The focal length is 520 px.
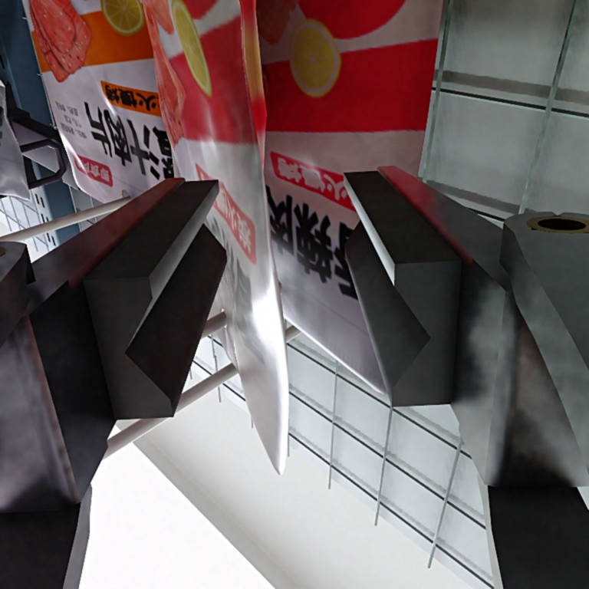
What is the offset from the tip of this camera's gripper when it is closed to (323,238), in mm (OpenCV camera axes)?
(12, -1, 53)

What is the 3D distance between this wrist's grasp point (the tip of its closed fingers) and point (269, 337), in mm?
29

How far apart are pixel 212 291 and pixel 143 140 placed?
0.184m

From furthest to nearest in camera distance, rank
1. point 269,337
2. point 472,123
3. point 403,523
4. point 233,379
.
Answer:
point 233,379, point 403,523, point 472,123, point 269,337

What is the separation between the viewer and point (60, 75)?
27.3 cm

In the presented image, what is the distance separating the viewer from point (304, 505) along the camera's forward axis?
2.711 feet

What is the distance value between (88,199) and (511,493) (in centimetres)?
59.2

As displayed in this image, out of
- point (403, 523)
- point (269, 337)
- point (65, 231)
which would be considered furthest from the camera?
point (65, 231)

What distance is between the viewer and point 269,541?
38.88 inches

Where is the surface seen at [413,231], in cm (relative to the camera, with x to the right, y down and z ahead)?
(1.6, -0.8, 6.9)

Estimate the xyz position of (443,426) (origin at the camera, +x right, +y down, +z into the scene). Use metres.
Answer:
(0.094, 0.083, 0.325)

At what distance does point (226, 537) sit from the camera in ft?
3.799

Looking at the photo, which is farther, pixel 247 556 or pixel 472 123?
pixel 247 556

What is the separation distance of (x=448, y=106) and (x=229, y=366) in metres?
0.154

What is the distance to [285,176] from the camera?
6.86 inches

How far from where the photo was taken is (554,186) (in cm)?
22.0

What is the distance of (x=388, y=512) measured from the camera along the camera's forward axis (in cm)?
40.7

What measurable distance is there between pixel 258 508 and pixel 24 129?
77.0 cm

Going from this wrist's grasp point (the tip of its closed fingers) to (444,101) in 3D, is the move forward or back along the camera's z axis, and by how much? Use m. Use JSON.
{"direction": "forward", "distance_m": 0.122}

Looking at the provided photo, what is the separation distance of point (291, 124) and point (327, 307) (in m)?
0.066

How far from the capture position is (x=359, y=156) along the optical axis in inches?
5.55

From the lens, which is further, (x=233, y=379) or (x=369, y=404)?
(x=233, y=379)

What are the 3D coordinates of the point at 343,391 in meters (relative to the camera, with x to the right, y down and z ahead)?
(0.036, 0.072, 0.384)

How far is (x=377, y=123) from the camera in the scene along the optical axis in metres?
0.132

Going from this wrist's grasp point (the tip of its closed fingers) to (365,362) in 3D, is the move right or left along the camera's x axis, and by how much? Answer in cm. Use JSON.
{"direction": "right", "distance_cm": 2.7}

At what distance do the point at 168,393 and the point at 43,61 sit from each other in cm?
28.6

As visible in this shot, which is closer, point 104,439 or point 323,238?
point 104,439
